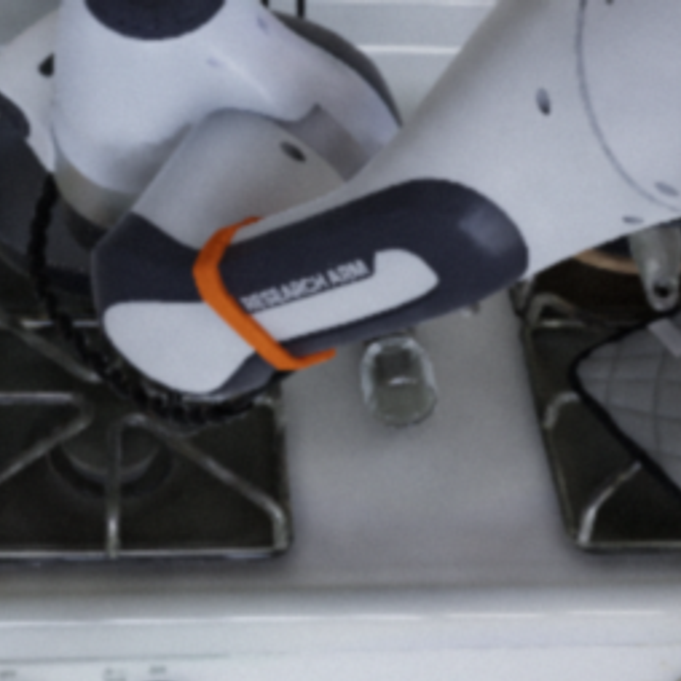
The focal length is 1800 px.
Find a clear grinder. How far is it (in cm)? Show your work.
Pixel: (390, 371)
Opposite edges: (364, 388), (431, 371)
Size in the image = √((431 − 364)² + (388 − 371)²) = 69 px
True size ≈ 4.4 cm
Depth = focal length × true size ÷ size in the image = 1800 × 4.4 ÷ 69 = 114.8 cm
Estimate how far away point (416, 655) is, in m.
1.093
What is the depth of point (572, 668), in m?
1.111
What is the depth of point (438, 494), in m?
1.156
